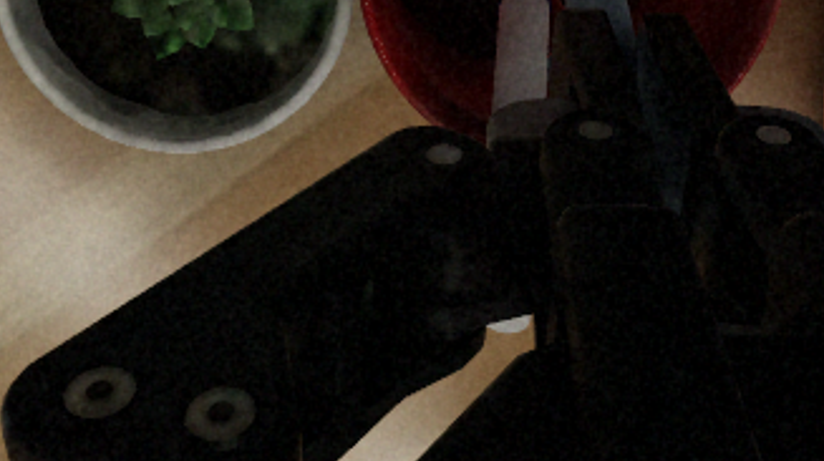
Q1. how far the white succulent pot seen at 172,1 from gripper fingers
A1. 4.6 in

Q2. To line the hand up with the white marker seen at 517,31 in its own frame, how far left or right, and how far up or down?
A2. left by 0.3 in, down by 0.8 in

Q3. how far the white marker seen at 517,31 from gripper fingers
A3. 2.6 in

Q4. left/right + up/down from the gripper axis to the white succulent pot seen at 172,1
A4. left by 3.4 in, down by 0.8 in

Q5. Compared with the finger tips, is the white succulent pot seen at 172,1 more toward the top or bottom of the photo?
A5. top

